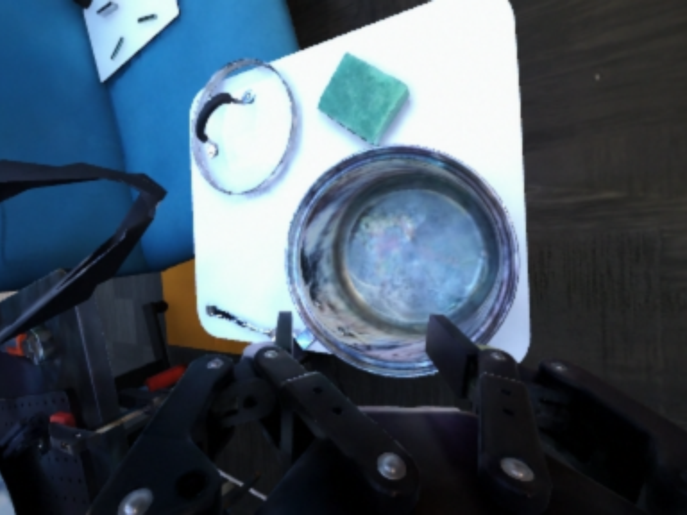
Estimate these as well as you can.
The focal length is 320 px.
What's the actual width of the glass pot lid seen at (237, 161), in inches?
around 5 in

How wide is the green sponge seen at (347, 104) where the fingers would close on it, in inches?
around 3 in

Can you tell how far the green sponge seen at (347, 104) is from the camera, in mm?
around 335 mm

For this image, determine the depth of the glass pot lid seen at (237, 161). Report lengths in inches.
around 16 in

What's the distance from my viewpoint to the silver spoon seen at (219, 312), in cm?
around 47 cm

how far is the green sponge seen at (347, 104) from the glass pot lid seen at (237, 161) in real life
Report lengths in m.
around 0.15 m

